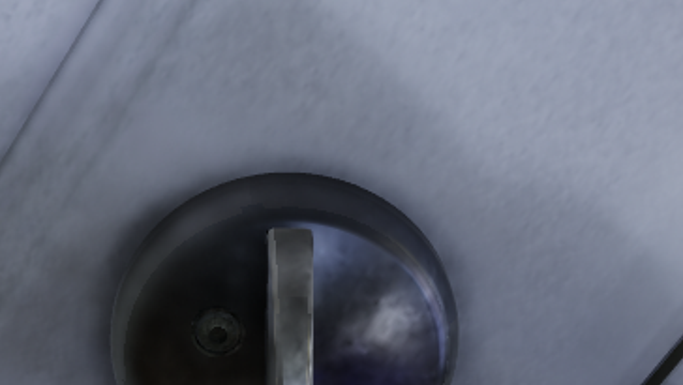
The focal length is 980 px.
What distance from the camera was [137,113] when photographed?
16.6 cm

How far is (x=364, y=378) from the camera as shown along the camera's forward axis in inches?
6.80

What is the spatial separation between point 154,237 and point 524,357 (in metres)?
0.073

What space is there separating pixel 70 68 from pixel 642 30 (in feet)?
0.324

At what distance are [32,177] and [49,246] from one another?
13mm

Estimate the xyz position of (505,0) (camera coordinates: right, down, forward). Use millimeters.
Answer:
(27, -32, 165)

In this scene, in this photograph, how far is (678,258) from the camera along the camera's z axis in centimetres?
18.4

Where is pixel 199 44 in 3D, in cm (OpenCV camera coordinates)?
(-2.4, -2.5, 16.2)

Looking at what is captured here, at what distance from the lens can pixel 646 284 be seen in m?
0.185

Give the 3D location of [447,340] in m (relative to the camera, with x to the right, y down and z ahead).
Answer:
(0.018, 0.026, 0.176)

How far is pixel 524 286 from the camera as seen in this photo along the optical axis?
0.601ft

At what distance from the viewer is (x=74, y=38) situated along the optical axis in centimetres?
17.0

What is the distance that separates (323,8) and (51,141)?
5.4 centimetres

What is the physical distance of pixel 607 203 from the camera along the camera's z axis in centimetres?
17.9

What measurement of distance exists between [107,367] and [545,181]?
0.283ft

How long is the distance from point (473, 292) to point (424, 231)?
1.5cm

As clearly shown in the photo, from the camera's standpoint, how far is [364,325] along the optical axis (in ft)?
0.556

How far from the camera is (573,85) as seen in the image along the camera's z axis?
0.171 metres
